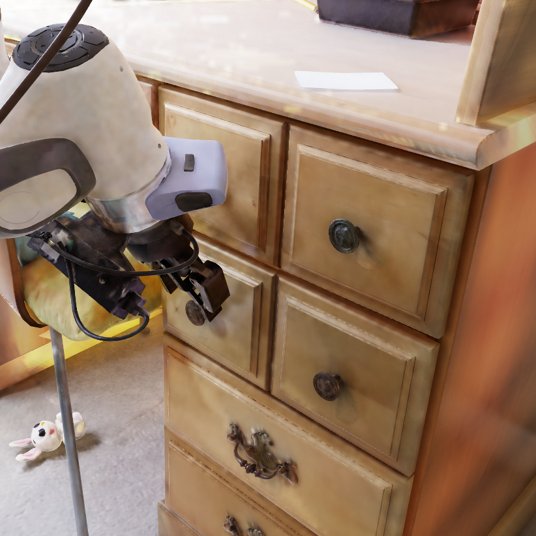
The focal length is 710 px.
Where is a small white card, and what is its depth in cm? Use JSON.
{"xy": [376, 77], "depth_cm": 65.4}
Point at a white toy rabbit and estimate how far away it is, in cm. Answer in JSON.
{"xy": [49, 438], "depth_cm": 125.8}
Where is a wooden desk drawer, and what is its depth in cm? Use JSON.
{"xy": [353, 193], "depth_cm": 61.4}
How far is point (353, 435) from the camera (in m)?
0.716
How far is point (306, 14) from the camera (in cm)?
98.6
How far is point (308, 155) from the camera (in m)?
0.635
